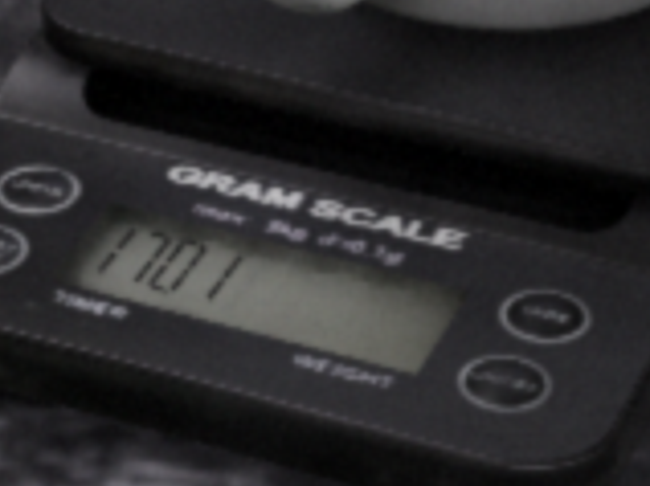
distance from camera to the surface at (337,55) = 52.9 centimeters.
measured distance the black scale at pixel (255,308) to the surface at (337,55) = 5.5 centimeters.
depth to the black scale at pixel (255,308) = 49.7 centimeters.
the surface at (10,198) camera range = 51.6 centimeters.
measured depth of the surface at (345,173) = 53.1 centimeters.
